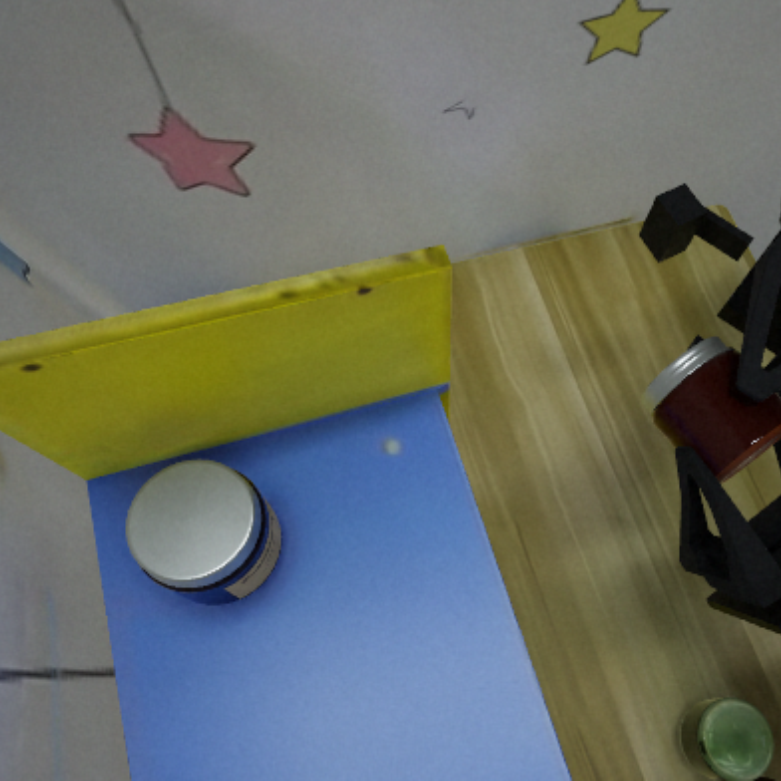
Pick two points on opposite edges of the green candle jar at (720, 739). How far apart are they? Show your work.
Real span ≈ 7.2 cm
Edges: (681, 739), (773, 739)
Span in the image = 773 − 681 = 92 px
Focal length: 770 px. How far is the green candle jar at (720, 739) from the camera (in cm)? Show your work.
Distance = focal length × real span / span in the image = 770 × 7.2 / 92 = 60.3 cm
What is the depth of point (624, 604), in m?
0.706
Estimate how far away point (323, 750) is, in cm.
37.9
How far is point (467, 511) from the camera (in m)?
0.433
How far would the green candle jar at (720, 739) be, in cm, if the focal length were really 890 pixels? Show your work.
Distance = focal length × real span / span in the image = 890 × 7.2 / 92 = 69.7 cm
